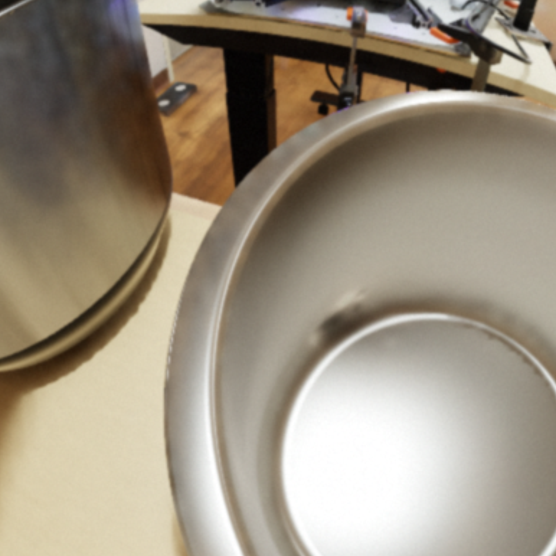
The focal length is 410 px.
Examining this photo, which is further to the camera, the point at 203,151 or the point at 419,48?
the point at 203,151

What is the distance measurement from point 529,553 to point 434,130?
0.776 ft

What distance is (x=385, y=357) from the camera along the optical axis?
249mm

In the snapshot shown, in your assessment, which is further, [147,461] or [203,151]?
[203,151]

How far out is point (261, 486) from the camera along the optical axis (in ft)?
0.642

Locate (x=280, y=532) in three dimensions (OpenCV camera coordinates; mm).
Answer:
(1, 131, 185)

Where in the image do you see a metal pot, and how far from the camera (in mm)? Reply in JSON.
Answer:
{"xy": [369, 438], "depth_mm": 219}

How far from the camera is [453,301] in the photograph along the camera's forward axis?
10.42 inches

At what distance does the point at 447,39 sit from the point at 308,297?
43.1 centimetres

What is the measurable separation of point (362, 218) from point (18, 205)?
15.4cm

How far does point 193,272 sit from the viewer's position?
0.327ft

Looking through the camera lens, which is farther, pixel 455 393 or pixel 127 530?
pixel 455 393

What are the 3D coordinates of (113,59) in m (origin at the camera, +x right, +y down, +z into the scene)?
(-0.078, -0.102, 0.164)

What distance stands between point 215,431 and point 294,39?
569 millimetres

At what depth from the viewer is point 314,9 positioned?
49.4 centimetres

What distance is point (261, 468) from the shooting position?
202 millimetres

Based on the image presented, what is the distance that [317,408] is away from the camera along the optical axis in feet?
0.758

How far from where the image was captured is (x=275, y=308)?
0.538ft
